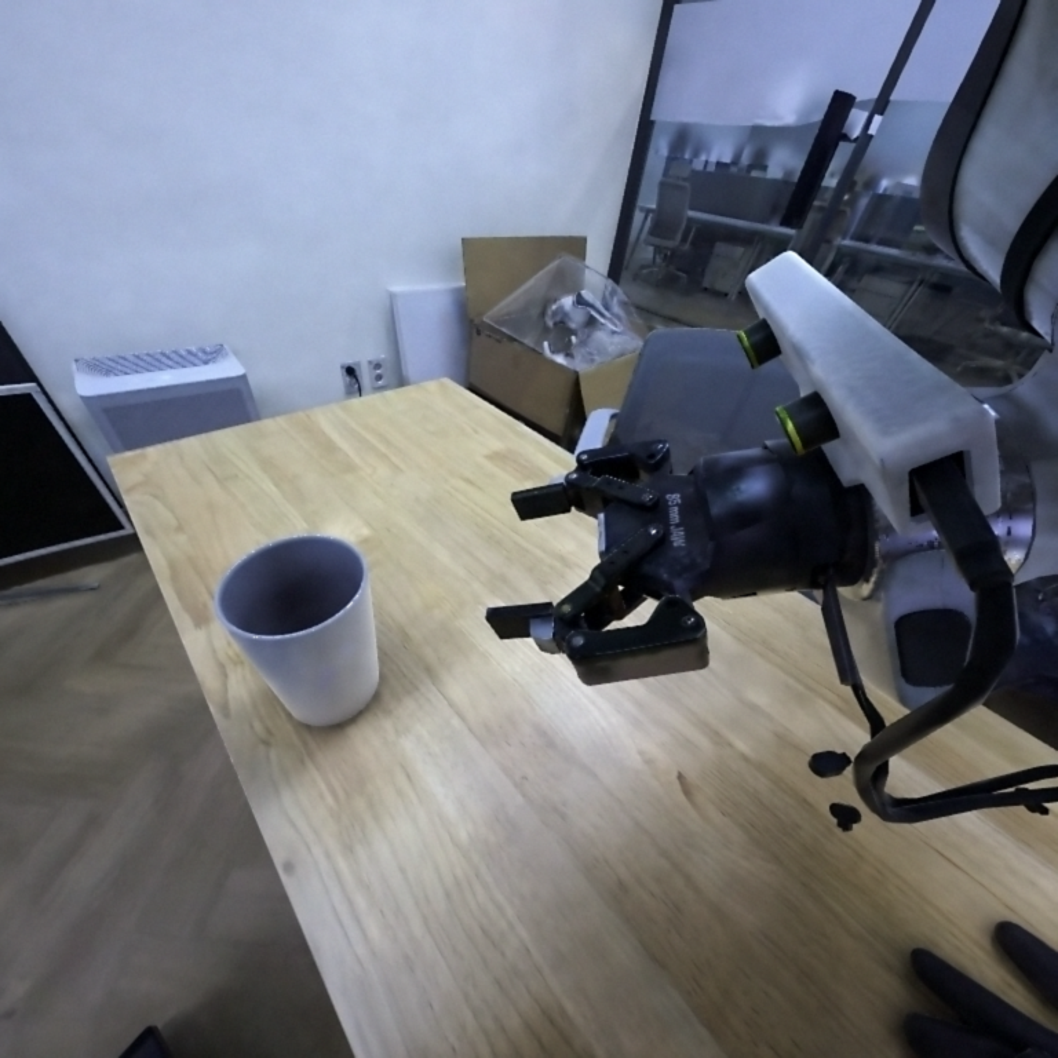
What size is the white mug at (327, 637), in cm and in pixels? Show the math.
Actual span ≈ 13.7 cm
Edge pixels: (260, 546), (371, 695)
Apparent span = √((371 - 260)² + (695 - 546)²) = 186 px
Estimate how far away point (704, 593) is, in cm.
19.9
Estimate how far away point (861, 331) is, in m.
0.125
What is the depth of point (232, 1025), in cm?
63.3
